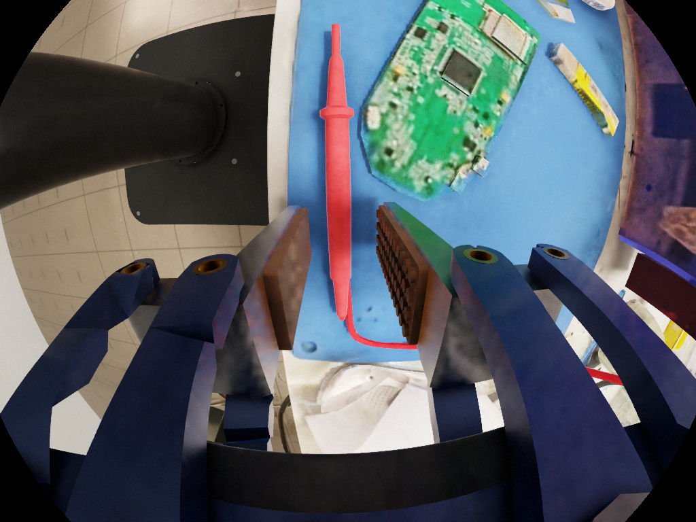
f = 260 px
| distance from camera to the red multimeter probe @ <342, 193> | 9.5 cm. |
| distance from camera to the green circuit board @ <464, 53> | 7.7 cm. |
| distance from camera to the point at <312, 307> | 12.8 cm. |
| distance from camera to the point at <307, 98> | 8.8 cm. |
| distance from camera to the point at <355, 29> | 7.6 cm. |
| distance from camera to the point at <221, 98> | 42.7 cm. |
